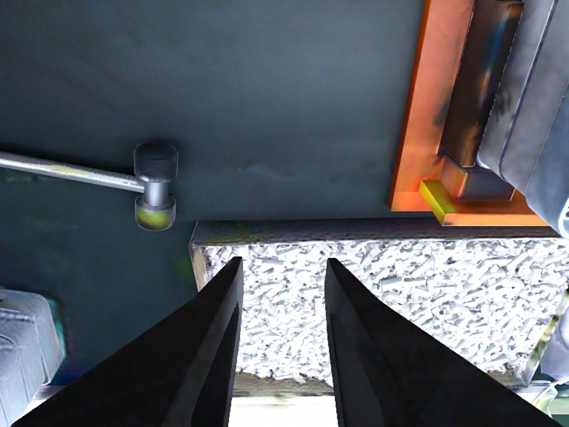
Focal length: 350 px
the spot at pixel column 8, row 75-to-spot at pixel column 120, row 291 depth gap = 10 cm
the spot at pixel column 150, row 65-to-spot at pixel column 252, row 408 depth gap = 16 cm
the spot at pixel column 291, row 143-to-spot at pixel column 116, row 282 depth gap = 7 cm
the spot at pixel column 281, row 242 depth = 25 cm
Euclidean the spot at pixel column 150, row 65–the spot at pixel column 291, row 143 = 10 cm
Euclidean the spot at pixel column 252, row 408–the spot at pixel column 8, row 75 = 36 cm
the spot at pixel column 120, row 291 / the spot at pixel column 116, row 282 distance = 1 cm
